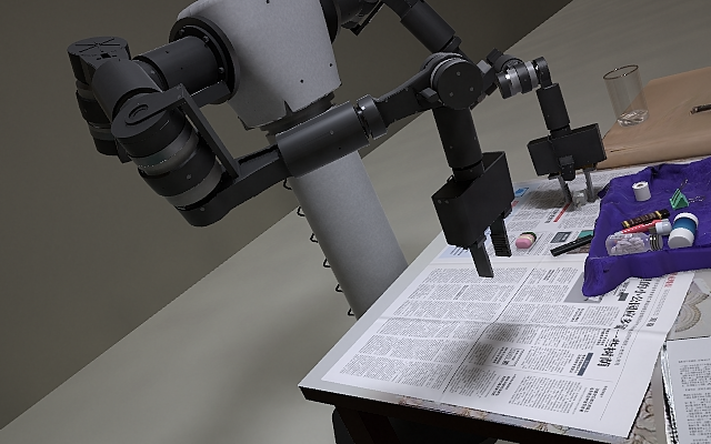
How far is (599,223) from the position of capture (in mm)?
1113

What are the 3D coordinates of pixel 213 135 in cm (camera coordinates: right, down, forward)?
(-16.5, -10.1, 68.8)

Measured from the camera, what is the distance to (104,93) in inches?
31.71

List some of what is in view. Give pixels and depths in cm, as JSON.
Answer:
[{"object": "black rectangular case", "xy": [566, 250], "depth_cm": 113.9}, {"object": "clear drinking glass", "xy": [636, 113], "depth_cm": 143.6}]

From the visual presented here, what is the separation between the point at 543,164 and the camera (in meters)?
1.282

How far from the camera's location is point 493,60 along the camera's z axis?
1500 millimetres

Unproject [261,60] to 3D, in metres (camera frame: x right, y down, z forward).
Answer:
(-0.186, -0.320, 1.169)

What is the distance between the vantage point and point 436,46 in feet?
4.983

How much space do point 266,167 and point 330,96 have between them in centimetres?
62.1

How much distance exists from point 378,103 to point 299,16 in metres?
0.603

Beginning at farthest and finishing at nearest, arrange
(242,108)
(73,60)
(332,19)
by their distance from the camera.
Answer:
1. (332,19)
2. (242,108)
3. (73,60)

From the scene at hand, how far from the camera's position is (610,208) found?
3.819ft

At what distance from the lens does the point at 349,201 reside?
133.2 centimetres

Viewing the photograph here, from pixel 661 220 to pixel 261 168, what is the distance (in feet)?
2.478

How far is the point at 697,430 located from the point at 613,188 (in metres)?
0.653

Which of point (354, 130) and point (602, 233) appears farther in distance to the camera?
point (602, 233)

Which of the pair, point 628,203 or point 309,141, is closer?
point 309,141

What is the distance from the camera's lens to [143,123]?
0.633 m
